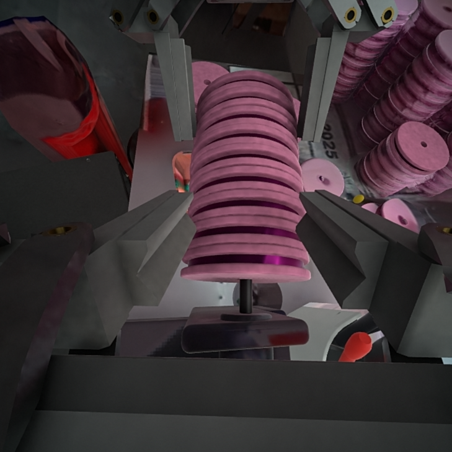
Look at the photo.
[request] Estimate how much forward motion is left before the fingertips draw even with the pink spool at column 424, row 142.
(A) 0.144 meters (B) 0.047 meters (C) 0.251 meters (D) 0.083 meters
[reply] C
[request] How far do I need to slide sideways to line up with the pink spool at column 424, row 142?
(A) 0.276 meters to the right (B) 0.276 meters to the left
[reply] A
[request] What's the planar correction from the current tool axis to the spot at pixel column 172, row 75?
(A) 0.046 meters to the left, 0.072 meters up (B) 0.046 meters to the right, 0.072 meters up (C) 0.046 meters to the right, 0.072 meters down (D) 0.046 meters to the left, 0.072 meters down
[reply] A
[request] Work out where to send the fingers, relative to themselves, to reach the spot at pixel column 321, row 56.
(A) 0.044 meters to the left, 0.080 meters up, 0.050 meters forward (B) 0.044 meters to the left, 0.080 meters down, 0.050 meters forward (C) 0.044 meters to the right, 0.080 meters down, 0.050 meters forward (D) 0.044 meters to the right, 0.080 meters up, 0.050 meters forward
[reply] D
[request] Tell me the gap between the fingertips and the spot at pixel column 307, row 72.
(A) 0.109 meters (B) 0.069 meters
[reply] A
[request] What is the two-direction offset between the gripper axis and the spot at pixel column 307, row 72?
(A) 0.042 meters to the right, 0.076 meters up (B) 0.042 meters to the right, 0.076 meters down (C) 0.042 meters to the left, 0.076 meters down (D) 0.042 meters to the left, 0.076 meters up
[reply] A
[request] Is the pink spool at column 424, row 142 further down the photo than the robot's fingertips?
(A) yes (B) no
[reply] B
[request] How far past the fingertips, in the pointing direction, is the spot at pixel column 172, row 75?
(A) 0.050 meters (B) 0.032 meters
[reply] A
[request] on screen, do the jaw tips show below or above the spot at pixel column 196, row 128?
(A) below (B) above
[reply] A
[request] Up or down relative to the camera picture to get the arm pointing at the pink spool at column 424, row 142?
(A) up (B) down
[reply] A
